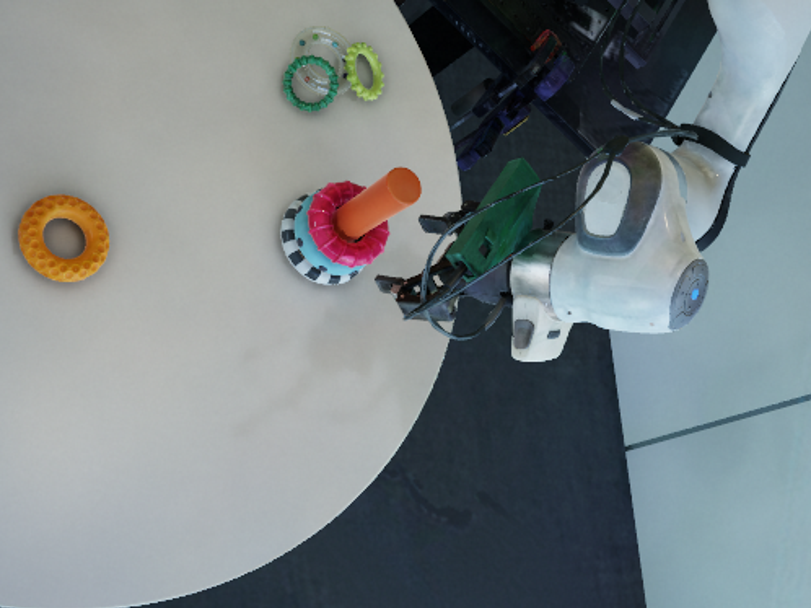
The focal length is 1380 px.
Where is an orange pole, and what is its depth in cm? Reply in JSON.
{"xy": [401, 180], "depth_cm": 138.2}
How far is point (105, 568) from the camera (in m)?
1.33
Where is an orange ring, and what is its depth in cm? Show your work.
Location: (31, 224)
Edge pixels: (18, 237), (109, 237)
Apparent size = 109 - 18 = 91 px
Real size: about 8.8 cm
Depth = focal length * real size / apparent size = 1380 * 8.8 / 91 = 133.5 cm
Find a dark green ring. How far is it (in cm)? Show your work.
Location: (326, 62)
Edge pixels: (291, 63), (330, 102)
Apparent size = sqrt((330 - 291)^2 + (102 - 63)^2) = 55 px
Real size: about 6.1 cm
Depth = focal length * real size / apparent size = 1380 * 6.1 / 55 = 153.1 cm
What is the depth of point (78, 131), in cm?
142.1
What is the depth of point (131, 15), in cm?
148.2
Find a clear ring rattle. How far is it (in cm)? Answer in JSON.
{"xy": [336, 44], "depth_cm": 159.0}
